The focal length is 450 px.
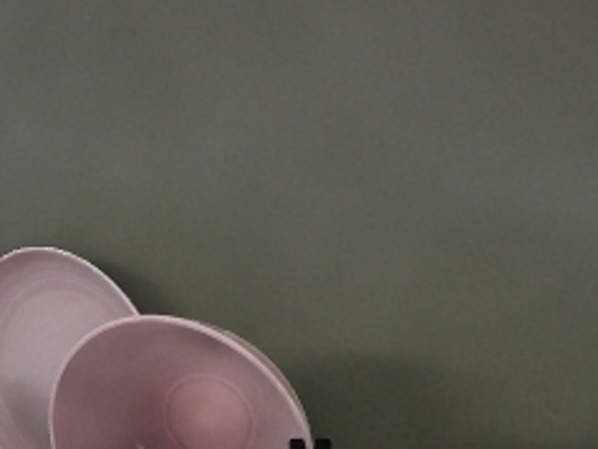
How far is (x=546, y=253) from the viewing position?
0.238 m

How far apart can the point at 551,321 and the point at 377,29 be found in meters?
0.208

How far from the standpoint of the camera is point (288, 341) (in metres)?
0.260

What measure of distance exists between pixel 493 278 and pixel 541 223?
4.5cm

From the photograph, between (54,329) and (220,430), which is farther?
(54,329)

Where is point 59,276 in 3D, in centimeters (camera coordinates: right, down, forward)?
(-16.5, 3.3, 27.8)

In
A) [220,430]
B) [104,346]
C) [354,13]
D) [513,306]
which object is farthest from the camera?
[354,13]

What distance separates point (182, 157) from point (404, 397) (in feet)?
0.661

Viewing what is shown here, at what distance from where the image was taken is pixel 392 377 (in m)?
0.248

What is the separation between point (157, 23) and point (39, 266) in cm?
19.0

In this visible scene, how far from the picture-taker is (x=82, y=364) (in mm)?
172

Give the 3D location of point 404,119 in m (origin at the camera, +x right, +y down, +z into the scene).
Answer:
(0.063, -0.063, 0.257)

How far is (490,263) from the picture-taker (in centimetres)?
24.3

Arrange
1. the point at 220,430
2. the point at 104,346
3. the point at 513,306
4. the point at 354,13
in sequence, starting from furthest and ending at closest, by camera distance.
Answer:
the point at 354,13, the point at 513,306, the point at 220,430, the point at 104,346

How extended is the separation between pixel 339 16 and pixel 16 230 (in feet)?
0.919

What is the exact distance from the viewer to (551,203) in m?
0.239

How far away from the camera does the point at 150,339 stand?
192 millimetres

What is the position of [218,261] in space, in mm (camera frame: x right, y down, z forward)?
(-49, 22, 270)

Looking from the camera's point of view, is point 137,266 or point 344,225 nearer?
point 344,225

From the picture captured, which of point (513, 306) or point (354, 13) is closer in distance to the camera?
point (513, 306)

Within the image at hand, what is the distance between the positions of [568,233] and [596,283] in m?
0.036

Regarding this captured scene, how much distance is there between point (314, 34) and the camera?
0.886ft

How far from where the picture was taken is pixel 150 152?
0.928ft
